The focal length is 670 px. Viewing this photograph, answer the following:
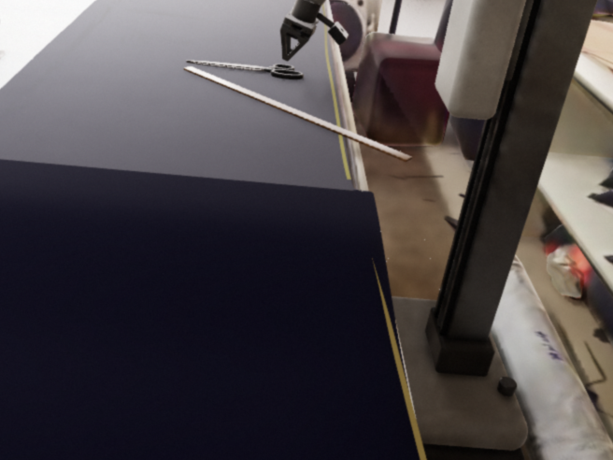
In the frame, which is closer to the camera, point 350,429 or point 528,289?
point 350,429

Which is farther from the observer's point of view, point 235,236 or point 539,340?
point 539,340

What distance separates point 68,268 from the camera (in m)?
0.899

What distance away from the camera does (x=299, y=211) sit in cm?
106.7

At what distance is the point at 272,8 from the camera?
214.0 centimetres

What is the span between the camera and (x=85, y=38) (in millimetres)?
1683

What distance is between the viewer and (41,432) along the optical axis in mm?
663

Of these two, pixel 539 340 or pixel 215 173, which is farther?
pixel 539 340

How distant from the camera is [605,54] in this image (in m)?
2.144

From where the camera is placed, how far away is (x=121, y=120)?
128.3 centimetres

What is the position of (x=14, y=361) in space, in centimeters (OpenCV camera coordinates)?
(-33.3, 15.0, 75.2)

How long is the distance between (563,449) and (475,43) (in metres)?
0.922

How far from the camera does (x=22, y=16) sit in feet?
6.206

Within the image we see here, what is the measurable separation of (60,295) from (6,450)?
0.255 meters

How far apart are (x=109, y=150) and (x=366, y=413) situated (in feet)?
2.230

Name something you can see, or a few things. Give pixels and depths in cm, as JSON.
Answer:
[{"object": "crumpled packaging", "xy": [571, 274], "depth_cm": 233.4}, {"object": "long wooden ruler", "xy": [316, 120], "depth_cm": 137.5}]

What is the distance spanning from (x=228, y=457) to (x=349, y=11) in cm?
299.3

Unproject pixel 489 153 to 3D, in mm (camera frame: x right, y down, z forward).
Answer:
(374, -157, 1384)
